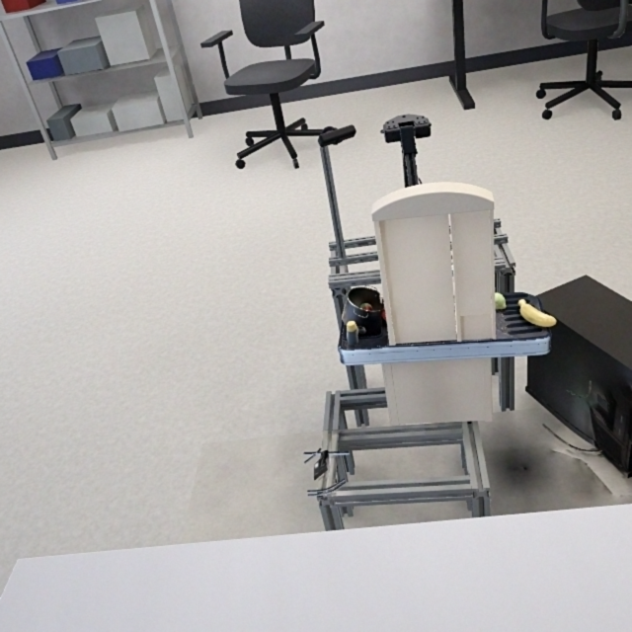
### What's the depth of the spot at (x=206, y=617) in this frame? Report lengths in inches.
29 in, roughly.

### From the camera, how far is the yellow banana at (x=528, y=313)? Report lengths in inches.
I'd estimate 57 in.

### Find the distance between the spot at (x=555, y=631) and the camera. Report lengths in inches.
Close to 26 in.

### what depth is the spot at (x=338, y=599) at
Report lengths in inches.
I'd say 29 in.

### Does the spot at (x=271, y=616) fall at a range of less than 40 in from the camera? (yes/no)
Yes

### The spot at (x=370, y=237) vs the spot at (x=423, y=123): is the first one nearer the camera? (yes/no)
No

